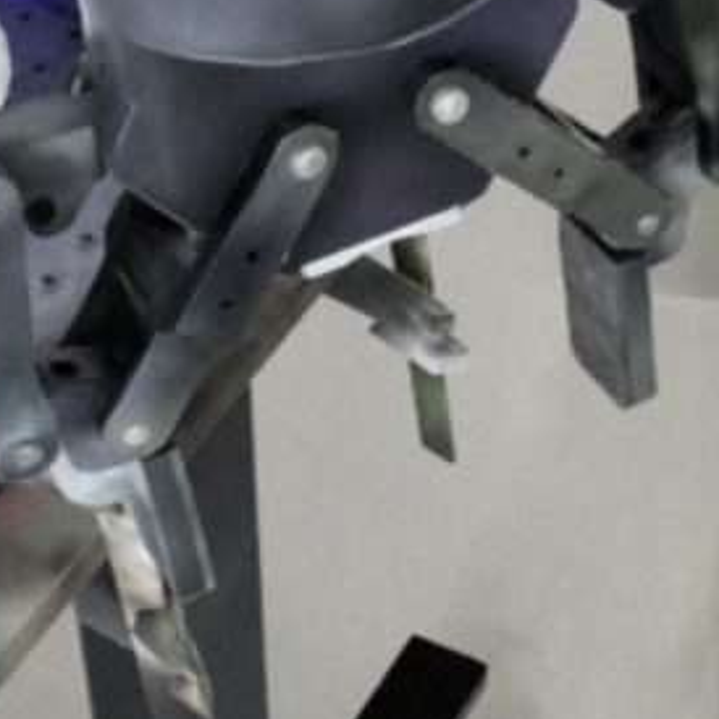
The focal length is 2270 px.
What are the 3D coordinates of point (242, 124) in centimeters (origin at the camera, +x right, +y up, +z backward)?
(-1.8, 3.7, -35.7)

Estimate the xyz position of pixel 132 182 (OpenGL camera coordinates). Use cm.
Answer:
(-3.5, 2.7, -35.6)

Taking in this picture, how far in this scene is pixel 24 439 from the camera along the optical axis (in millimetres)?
369

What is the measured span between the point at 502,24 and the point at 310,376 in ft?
4.890

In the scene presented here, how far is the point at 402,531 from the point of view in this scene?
1741mm

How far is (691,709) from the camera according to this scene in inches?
63.71

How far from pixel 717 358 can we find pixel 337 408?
0.316 metres

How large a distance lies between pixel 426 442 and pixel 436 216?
667 millimetres

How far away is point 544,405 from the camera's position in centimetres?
182.7

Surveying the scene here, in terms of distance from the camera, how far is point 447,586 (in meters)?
1.703

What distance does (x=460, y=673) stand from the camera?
1531 millimetres

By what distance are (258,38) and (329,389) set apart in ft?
4.989

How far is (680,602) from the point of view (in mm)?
1685

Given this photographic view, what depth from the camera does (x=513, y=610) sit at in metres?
1.685

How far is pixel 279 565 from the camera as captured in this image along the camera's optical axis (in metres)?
1.722

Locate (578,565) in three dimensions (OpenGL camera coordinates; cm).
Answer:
(16.6, -15.6, -171.2)
